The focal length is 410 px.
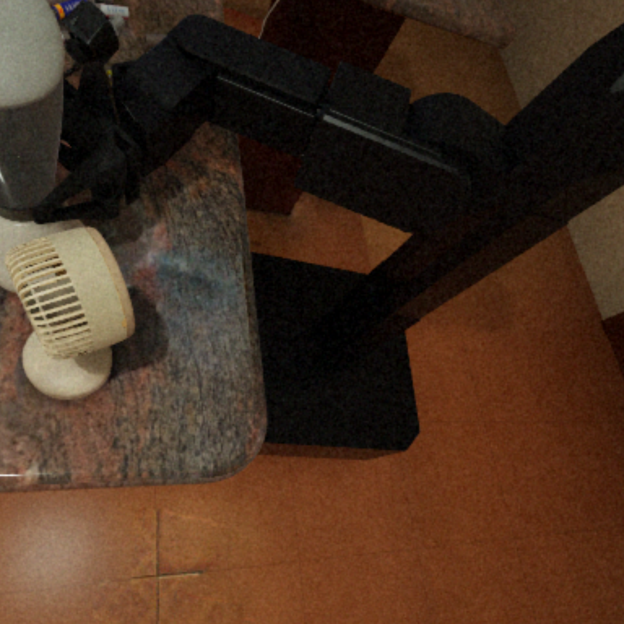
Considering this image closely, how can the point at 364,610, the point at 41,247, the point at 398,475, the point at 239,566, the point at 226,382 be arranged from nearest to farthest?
the point at 41,247 → the point at 226,382 → the point at 239,566 → the point at 364,610 → the point at 398,475

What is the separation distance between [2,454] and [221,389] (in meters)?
0.211

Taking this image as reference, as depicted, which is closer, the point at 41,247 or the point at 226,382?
the point at 41,247

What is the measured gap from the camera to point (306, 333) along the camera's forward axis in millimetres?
1264

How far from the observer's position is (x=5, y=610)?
77.2 cm

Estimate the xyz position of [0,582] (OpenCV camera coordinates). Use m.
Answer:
(-0.779, 0.680, 0.793)

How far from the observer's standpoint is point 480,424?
1.762 m

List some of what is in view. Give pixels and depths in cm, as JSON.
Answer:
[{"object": "cream desk fan", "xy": [59, 361], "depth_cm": 32.6}]

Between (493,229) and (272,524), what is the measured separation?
987 mm

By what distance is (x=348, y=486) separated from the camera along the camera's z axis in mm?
1362

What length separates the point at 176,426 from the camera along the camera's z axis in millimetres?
372

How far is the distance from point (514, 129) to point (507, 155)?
34 millimetres

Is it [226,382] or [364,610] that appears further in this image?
[364,610]

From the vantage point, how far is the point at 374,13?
122.2cm

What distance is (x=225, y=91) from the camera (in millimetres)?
426

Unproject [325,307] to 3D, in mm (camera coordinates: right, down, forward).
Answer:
(24, 7, 1345)

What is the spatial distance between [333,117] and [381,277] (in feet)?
2.089

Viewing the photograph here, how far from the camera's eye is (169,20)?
646 mm
